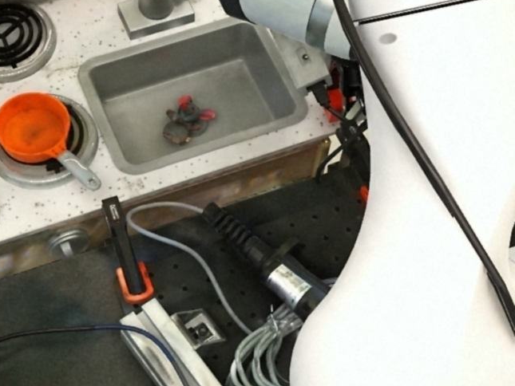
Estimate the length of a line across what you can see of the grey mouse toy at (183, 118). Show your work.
Real size ≈ 6.3 cm
Edge pixels: (164, 137), (198, 106)
Apparent size = √((198 − 164)² + (137 − 106)²) = 46 px
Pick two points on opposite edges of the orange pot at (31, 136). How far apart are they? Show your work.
Real size ≈ 6.9 cm
Edge pixels: (43, 160), (66, 107)
Apparent size = √((66 − 43)² + (160 − 107)²) = 58 px
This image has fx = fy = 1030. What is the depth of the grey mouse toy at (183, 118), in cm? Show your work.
Distance = focal length × real size ÷ apparent size = 1030 × 6.3 ÷ 46 = 141.1 cm
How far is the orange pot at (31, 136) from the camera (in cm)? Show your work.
Distance = focal length × real size ÷ apparent size = 1030 × 6.9 ÷ 58 = 122.5 cm
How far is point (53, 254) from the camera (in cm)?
124.5
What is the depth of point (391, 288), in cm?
52.2
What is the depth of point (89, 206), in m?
1.216
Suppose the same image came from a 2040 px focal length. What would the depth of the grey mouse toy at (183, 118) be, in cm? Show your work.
Distance = focal length × real size ÷ apparent size = 2040 × 6.3 ÷ 46 = 279.4 cm
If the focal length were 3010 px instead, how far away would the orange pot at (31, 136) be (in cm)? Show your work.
Distance = focal length × real size ÷ apparent size = 3010 × 6.9 ÷ 58 = 358.1 cm
